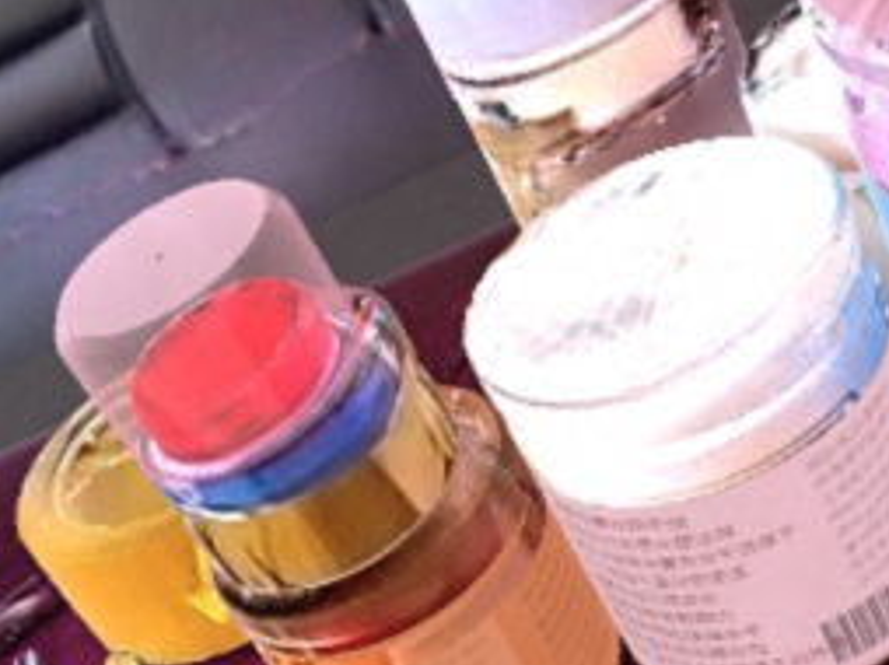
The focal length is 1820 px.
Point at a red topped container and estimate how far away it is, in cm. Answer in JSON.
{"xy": [236, 306], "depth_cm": 38.6}
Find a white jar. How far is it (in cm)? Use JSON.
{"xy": [782, 519], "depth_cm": 40.2}
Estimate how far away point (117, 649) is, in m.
0.596
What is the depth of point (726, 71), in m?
0.473
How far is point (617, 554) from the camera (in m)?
0.425
